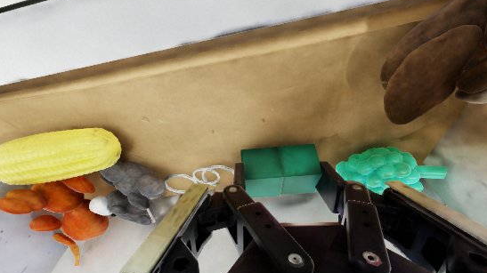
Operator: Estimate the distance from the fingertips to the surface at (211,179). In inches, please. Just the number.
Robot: 2.8
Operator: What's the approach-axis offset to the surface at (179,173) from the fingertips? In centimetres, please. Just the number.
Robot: 2.0
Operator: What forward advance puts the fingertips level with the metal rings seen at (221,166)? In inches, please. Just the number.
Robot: 0.6
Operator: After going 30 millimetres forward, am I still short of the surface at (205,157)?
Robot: No.
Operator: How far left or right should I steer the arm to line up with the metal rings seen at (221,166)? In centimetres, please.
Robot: left 4.7
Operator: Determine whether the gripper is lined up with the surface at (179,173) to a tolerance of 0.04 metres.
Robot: No.
